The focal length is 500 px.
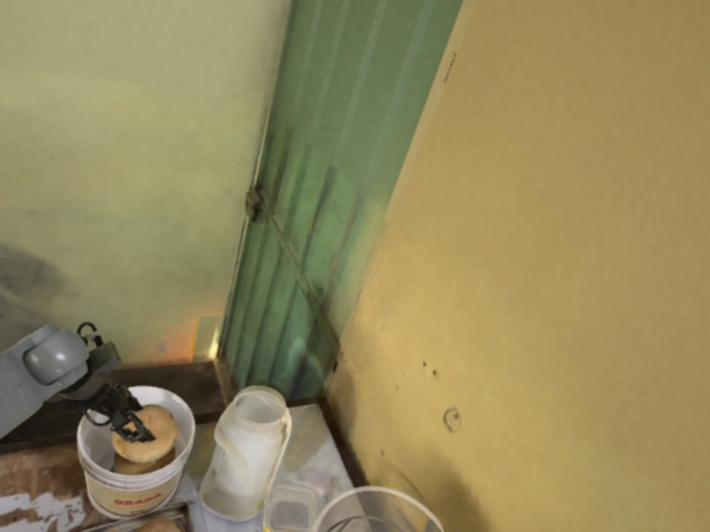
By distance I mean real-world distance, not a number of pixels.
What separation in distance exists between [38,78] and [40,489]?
1239 mm

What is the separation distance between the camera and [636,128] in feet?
2.174

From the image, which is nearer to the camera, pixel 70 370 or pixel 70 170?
pixel 70 370

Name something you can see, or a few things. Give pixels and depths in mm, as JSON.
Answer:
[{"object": "translucent white plastic jug", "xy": [251, 454], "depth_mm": 978}]

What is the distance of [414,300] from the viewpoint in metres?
1.094

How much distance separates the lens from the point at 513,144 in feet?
2.784

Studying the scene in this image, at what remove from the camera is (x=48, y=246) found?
76.45 inches

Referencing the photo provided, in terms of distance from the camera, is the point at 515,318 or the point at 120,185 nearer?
the point at 515,318

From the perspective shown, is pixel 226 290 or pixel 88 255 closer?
pixel 88 255

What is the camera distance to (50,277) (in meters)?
2.026

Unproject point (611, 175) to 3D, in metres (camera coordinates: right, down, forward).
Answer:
(0.353, -0.124, 0.694)

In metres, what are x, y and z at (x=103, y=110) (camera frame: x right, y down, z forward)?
(-0.856, -0.531, 1.719)

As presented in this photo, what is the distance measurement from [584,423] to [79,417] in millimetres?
2183

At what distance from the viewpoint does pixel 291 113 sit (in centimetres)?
172.8

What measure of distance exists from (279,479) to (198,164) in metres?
1.267

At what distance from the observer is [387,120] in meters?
1.216

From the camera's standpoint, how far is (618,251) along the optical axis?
68.7 centimetres

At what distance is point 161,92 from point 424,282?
1.248 m
